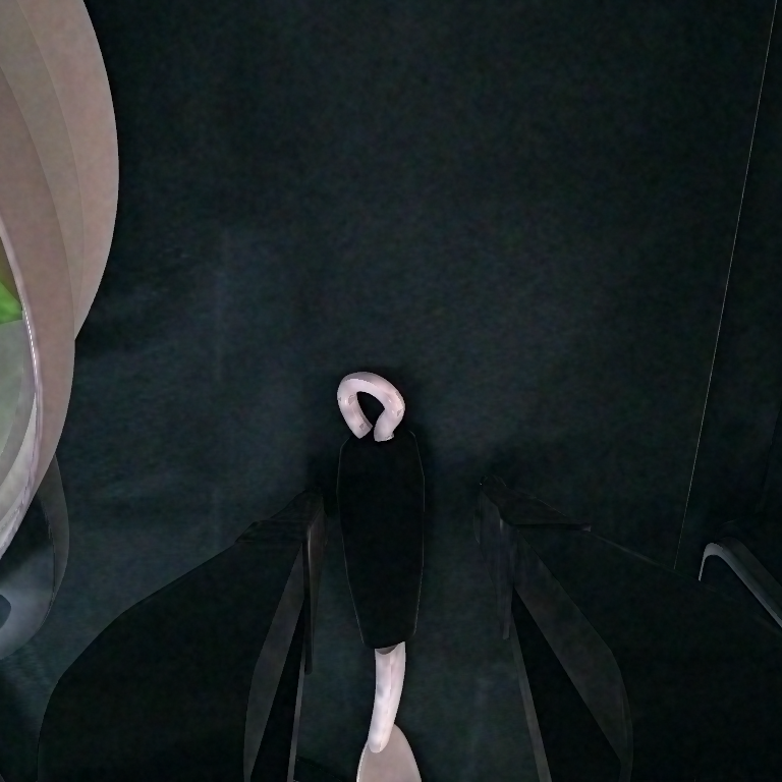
In the approach direction, what's the distance between the fingertips and the surface at x=457, y=733? Answer in centimetres. Leave out the unit.
Answer:
1.4
Teleop check — nudging the hand 2.6 cm forward, would it still be short of the surface at x=502, y=755?
Answer:
Nope.
Is the surface at x=457, y=733 to your left, gripper-wise?
Answer:
Nope.
In the image from the wrist camera, what shift lines the gripper up on the surface at x=502, y=755? Answer in centimetres. Leave out the unit. Positive means right and down.
Answer:
(3.1, 10.3)
